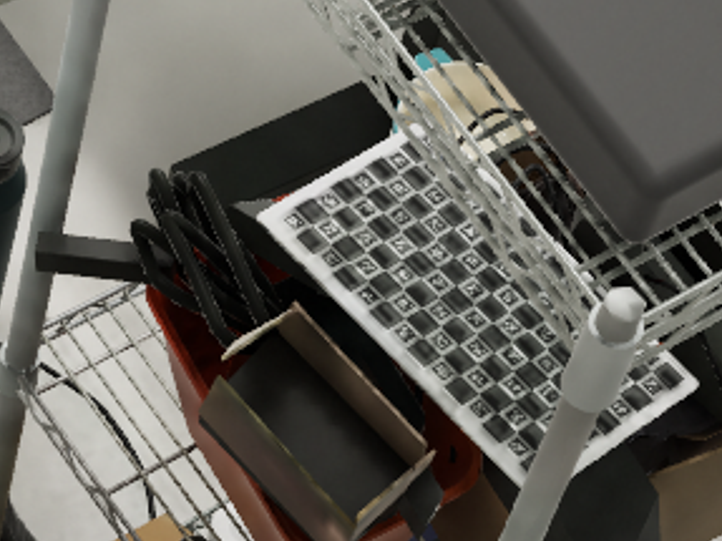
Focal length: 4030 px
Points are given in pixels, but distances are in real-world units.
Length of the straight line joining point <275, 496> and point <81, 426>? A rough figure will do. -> About 1.2 meters.
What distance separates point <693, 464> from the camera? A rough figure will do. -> About 3.0 meters.
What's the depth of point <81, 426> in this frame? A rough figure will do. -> About 4.0 meters.
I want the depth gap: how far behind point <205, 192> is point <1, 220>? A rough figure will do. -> About 1.0 meters.
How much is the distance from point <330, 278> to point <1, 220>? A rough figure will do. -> About 1.0 meters.
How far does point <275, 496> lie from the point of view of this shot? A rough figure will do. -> About 2.9 meters.
